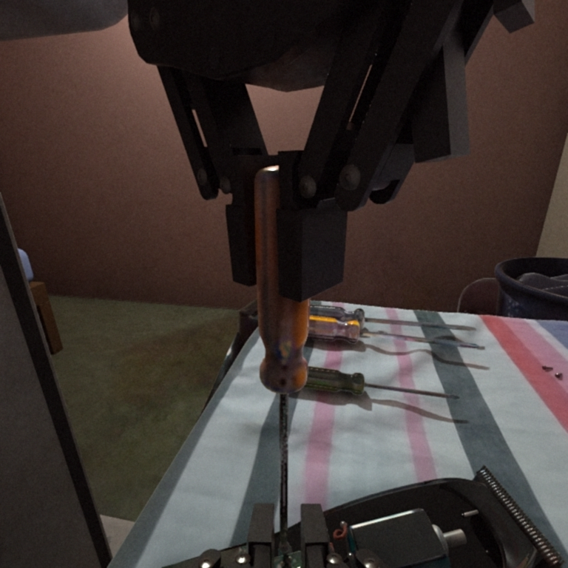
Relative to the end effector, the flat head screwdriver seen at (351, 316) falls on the right.
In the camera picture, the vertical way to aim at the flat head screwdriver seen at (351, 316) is up.
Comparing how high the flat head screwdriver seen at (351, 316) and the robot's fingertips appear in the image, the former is higher.
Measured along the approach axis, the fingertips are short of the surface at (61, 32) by 4.8 cm.
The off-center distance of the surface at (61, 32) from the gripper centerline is 13.1 cm to the left.
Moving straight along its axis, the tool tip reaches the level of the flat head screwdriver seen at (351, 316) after 20.1 cm.
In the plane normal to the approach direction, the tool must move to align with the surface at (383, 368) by 8.0 cm to the right and 3.4 cm up.
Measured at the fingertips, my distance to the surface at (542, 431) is 18.4 cm.
